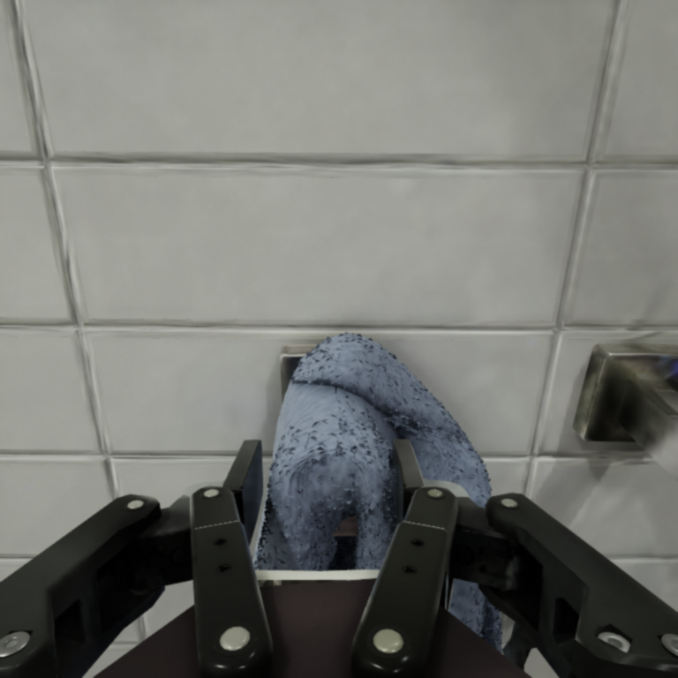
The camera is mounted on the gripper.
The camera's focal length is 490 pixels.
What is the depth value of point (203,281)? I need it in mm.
around 226 mm
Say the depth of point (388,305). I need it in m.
around 0.230 m
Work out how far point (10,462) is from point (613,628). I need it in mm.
around 288 mm
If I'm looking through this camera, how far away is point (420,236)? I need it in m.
around 0.218 m
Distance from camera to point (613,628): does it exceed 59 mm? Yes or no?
yes
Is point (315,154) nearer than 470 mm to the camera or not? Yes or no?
yes
